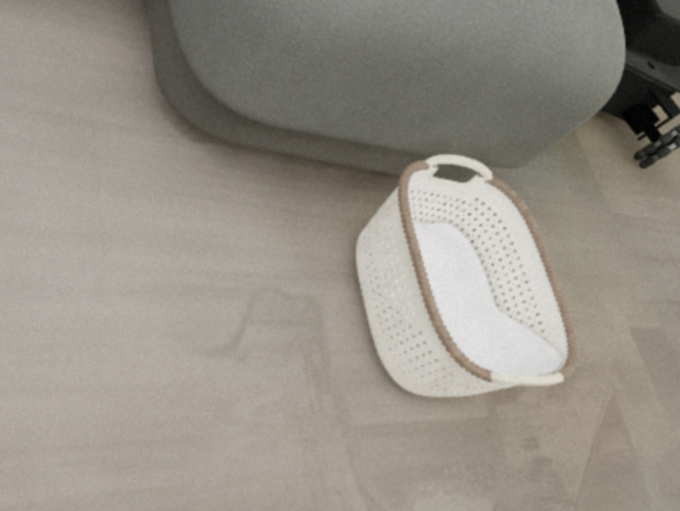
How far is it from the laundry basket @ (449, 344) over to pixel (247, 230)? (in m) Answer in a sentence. I get 0.286 metres.
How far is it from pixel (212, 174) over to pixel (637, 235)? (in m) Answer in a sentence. I get 0.933 metres.
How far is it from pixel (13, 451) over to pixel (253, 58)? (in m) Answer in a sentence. I get 0.445 metres.
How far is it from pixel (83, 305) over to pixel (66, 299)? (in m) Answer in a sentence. I get 0.018 metres.
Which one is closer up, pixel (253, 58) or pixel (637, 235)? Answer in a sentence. Pixel (253, 58) sits closer.
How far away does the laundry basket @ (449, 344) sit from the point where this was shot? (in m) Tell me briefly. Looks like 0.722 metres.
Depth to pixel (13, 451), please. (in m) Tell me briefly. 0.553 metres or so.
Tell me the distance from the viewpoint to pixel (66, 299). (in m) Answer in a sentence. It's about 0.646 metres away.
